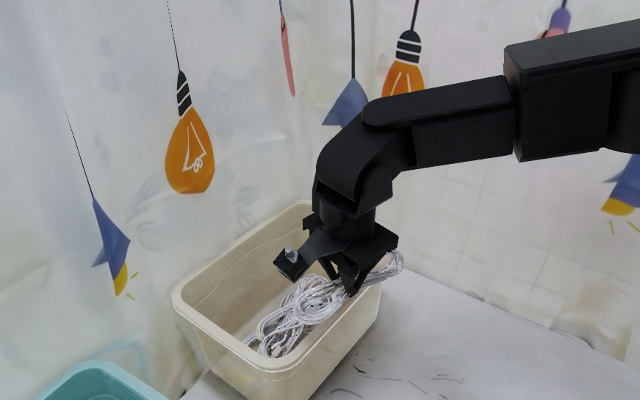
**Tell me if the surface at [200, 331] is beyond 45 cm from the camera.**
yes

**From this vantage point, how far off is the surface at [544, 99]? Give it in centimetres.**
43.5

**depth from camera for the white cable hank near [342, 294]
Give it in centimetres.**
58.1

